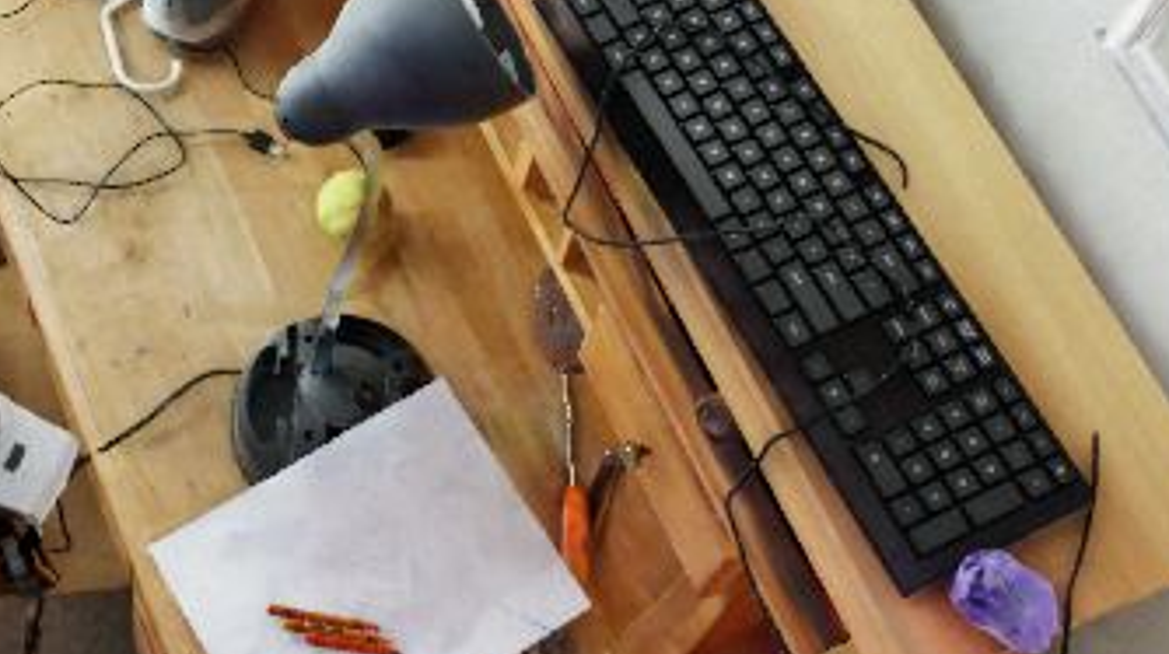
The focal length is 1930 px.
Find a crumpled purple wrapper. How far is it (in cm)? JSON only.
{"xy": [992, 585], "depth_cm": 106.0}
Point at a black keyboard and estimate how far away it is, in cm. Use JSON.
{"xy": [922, 438], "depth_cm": 111.8}
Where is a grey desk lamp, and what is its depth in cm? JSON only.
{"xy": [470, 64], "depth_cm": 112.5}
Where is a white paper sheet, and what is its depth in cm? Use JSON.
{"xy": [404, 540], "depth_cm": 148.9}
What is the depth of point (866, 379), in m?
1.13
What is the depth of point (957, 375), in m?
1.13
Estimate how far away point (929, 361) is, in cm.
113.8
